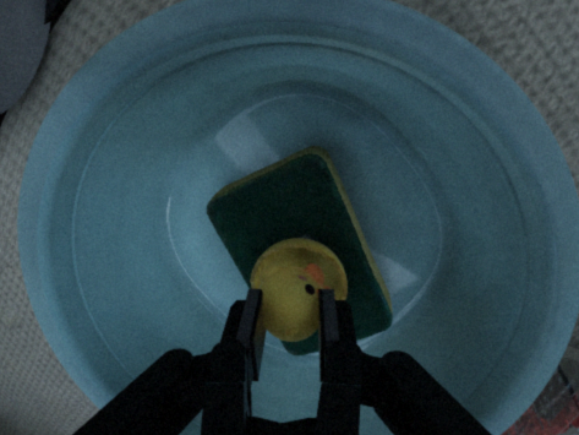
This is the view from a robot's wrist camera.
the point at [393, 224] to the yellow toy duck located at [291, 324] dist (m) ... 0.10
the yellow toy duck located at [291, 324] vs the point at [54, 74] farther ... point at [54, 74]
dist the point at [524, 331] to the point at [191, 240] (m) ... 0.20
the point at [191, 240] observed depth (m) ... 0.25
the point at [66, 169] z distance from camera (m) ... 0.15
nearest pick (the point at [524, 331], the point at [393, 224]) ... point at [524, 331]
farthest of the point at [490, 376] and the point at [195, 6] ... point at [490, 376]
